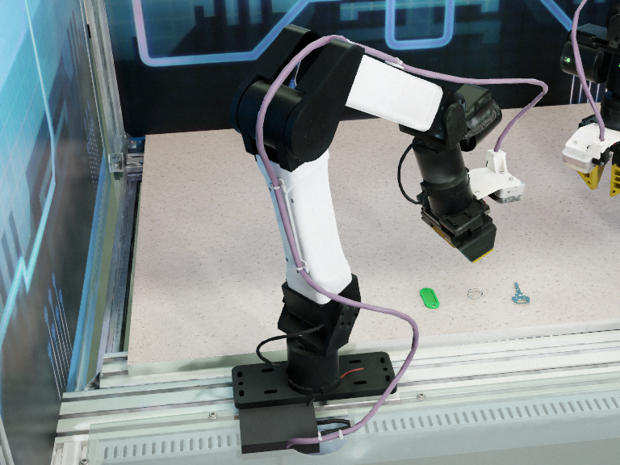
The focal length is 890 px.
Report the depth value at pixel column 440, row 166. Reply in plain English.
It's 1.10 metres away.
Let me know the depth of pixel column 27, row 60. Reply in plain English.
1.07 metres, roughly.
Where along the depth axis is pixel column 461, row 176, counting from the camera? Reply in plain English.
Roughly 1.13 metres.
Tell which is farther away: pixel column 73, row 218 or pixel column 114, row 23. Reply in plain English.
Pixel column 114, row 23 is the more distant one.
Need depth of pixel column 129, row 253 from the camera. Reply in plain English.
That's 1.49 metres.
